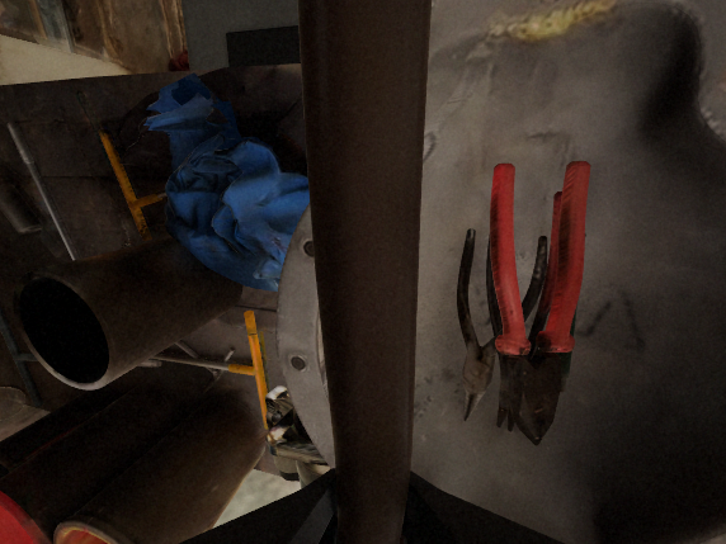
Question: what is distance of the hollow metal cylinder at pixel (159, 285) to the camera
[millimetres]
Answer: 262 mm.

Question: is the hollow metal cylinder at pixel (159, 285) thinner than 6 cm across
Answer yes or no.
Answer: No.

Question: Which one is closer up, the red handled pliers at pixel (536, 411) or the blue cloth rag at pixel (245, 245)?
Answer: The red handled pliers.

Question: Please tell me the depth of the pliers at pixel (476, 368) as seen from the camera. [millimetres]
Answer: 235 mm.

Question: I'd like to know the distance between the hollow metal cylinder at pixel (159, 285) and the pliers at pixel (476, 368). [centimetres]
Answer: 25.0 cm.

